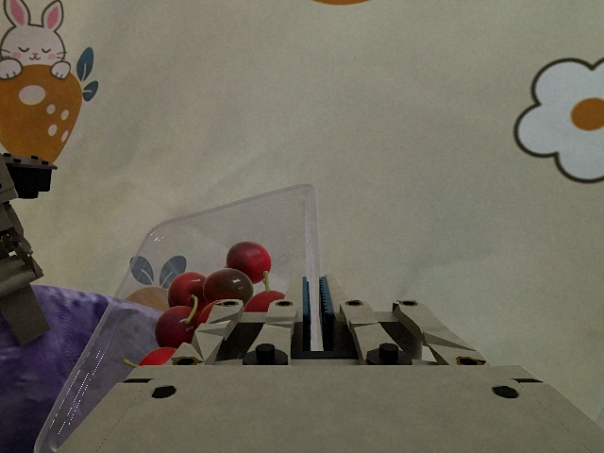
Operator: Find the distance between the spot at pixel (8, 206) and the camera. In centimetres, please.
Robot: Around 23.7cm.
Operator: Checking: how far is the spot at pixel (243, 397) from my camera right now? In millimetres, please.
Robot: Around 71mm.
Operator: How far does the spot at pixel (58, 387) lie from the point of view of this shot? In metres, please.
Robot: Around 0.324m.
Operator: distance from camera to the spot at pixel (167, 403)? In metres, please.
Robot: Around 0.069m.
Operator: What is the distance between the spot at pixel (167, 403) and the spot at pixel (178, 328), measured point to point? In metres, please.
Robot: Around 0.175m.
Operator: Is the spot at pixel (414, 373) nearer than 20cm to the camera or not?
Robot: Yes.
